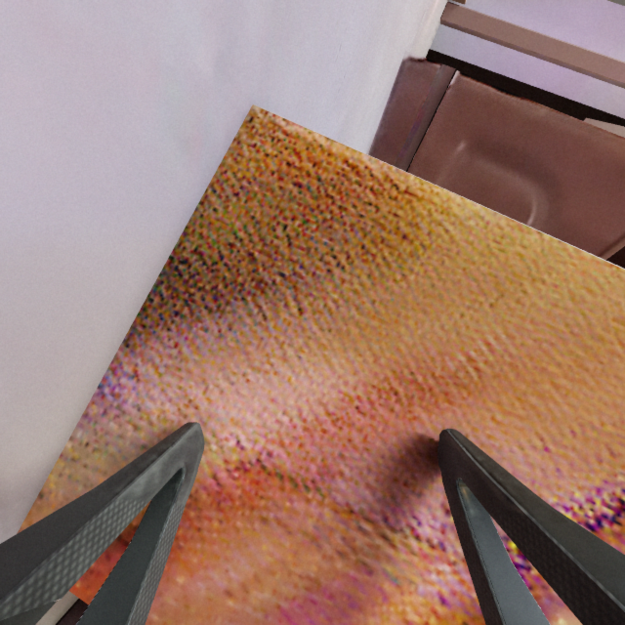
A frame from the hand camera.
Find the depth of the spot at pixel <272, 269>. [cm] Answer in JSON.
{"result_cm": 10.7}
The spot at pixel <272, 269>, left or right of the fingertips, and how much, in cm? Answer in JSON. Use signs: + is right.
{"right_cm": -2.1}
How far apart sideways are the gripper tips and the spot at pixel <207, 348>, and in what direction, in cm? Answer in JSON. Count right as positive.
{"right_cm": -4.8}
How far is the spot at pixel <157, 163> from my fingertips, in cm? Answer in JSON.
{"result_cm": 11.6}
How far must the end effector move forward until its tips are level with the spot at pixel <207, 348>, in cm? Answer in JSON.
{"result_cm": 2.0}
